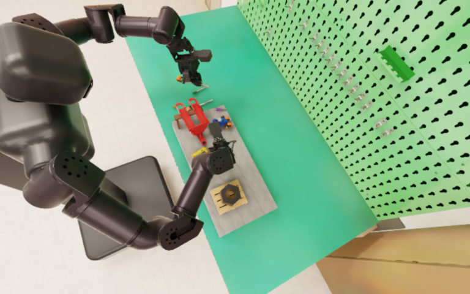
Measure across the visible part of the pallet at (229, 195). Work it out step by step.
Real size ≈ 14.3 cm
Edge pixels: (214, 202), (242, 190)
Size in pixels = √((242 - 214)² + (202 - 190)²) = 30 px
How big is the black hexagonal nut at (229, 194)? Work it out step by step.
Real size ≈ 10.3 cm
Edge pixels: (222, 202), (238, 186)
Size in pixels = √((238 - 222)² + (202 - 186)²) = 23 px
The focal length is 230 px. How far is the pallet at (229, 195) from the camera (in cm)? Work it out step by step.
Distance = focal length × real size / size in pixels = 230 × 14.3 / 30 = 109.6 cm
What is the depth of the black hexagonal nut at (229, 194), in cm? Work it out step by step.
Distance = focal length × real size / size in pixels = 230 × 10.3 / 23 = 103.0 cm
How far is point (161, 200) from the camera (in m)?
1.67
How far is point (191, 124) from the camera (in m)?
1.14
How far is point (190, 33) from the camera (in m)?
1.62
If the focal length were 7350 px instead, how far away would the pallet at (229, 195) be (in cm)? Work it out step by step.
Distance = focal length × real size / size in pixels = 7350 × 14.3 / 30 = 3503.5 cm
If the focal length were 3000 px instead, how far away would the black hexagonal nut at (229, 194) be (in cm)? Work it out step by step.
Distance = focal length × real size / size in pixels = 3000 × 10.3 / 23 = 1343.5 cm
